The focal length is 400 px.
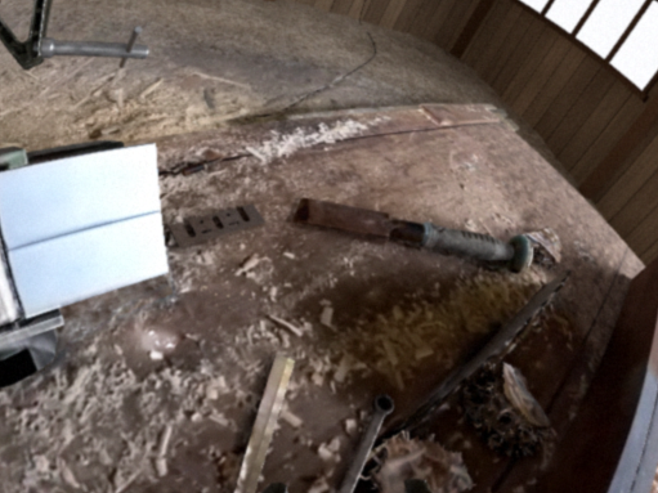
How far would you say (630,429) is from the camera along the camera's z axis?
0.209 m

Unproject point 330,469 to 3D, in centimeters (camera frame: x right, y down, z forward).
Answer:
(-0.1, 14.3, 22.8)

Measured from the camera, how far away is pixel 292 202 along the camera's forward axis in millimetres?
381

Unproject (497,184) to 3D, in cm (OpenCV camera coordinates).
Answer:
(26.1, -9.7, 57.1)

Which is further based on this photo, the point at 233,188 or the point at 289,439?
the point at 233,188

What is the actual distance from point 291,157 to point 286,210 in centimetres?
8.6

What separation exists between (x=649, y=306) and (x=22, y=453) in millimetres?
622

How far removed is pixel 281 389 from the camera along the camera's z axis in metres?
0.251

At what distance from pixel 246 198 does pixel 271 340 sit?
144 millimetres

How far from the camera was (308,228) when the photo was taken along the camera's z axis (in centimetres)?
36.5

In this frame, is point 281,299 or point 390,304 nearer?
point 281,299

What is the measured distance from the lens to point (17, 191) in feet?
0.522

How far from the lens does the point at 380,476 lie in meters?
0.227

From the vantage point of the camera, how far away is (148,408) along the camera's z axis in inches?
8.45

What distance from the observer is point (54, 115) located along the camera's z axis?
1399mm

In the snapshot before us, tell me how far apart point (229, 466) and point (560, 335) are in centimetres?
37.5

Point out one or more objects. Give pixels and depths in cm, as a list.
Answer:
- chisel [424,232]: 38.7 cm

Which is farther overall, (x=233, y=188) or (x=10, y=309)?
(x=233, y=188)
